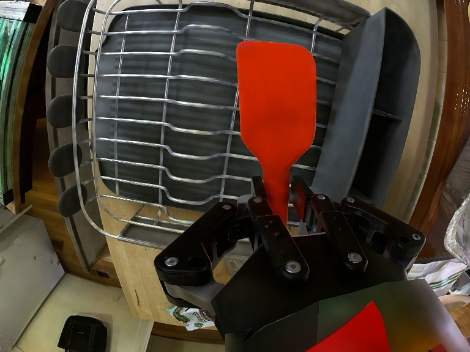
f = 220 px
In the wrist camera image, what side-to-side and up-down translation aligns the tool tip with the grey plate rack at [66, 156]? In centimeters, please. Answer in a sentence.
Aligning the claw with the grey plate rack at [66, 156] in the end effector's frame takes 24.0 cm left and 1.4 cm up.

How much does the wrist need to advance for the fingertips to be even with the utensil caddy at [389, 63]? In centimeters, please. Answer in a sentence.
Along where the gripper points, the separation between its tips and the utensil caddy is 6.0 cm.

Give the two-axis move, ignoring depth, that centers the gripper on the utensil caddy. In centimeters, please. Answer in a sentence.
You point straight at the utensil caddy after moving 14.5 cm right and 12.3 cm up.

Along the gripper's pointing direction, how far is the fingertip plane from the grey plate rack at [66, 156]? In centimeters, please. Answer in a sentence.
The forward offset of the grey plate rack at [66, 156] from the gripper's fingertips along the approach axis is 5.4 cm.

